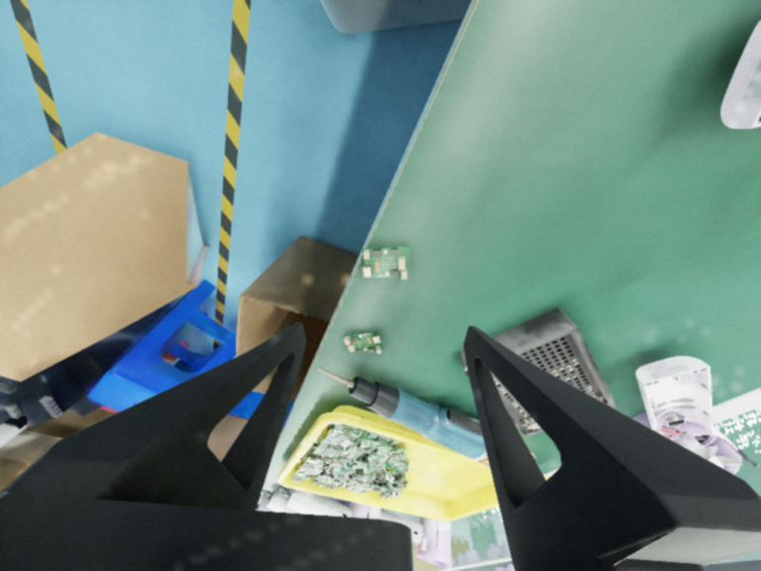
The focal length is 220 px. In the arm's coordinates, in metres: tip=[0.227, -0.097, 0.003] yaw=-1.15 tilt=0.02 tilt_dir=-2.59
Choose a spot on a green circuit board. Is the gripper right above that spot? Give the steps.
Green circuit board: at (374, 266)
Where the gripper would land: (386, 274)
Offset right in the picture ≈ -0.008 m
Offset up in the picture ≈ 0.008 m
Picture right, in the arm's axes = (cos(yaw), sin(yaw)) = (cos(-1.15), sin(-1.15)) = (0.408, -0.913)
Picture up, in the arm's axes = (-sin(yaw), cos(yaw)) = (0.913, 0.408)
Move = offset right · picture right + offset up · picture up = -0.008 · (0.408, -0.913) + 0.008 · (0.913, 0.408) = (0.004, 0.011) m
New position = tip + move = (0.227, -0.097) + (0.004, 0.011) = (0.231, -0.086) m
Length of the move = √(0.004² + 0.011²) = 0.012 m
Lined up (within 0.02 m)? 0.012 < 0.02, so yes
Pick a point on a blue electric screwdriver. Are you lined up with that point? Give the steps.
Blue electric screwdriver: at (412, 414)
Where the gripper would land: (386, 274)
Offset right in the picture ≈ 0.029 m
Offset up in the picture ≈ -0.145 m
Picture right, in the arm's axes = (cos(yaw), sin(yaw)) = (cos(-1.15), sin(-1.15)) = (0.408, -0.913)
Picture up, in the arm's axes = (-sin(yaw), cos(yaw)) = (0.913, 0.408)
Move = offset right · picture right + offset up · picture up = 0.029 · (0.408, -0.913) + (-0.145) · (0.913, 0.408) = (-0.121, -0.086) m
New position = tip + move = (0.227, -0.097) + (-0.121, -0.086) = (0.106, -0.183) m
Length of the move = √((-0.121)² + (-0.086)²) = 0.148 m
Lined up (within 0.02 m)? 0.148 ≥ 0.02, so no
